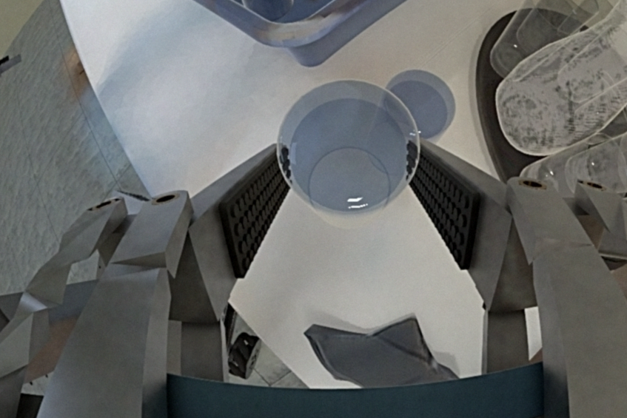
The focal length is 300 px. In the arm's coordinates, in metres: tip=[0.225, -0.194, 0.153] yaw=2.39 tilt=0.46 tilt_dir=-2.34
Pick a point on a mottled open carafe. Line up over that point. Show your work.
Mottled open carafe: pixel (619, 61)
Where the gripper would land: (348, 201)
Gap right in the picture ≈ 0.199 m
Gap up in the picture ≈ 0.080 m
Picture right, in the arm's axes = (cos(yaw), sin(yaw)) = (cos(2.39), sin(2.39)) = (-0.731, 0.683)
Picture up, in the arm's axes = (-sin(yaw), cos(yaw)) = (-0.683, -0.731)
Move = gap right × picture right + gap up × picture up = 0.199 × (-0.731, 0.683) + 0.080 × (-0.683, -0.731) = (-0.200, 0.077) m
Goal = tip + move = (0.225, -0.194) + (-0.200, 0.077) = (0.025, -0.117) m
Length of the move = √((-0.200)² + 0.077²) = 0.214 m
Already lined up (within 0.02 m)? 0.214 ≥ 0.02, so no
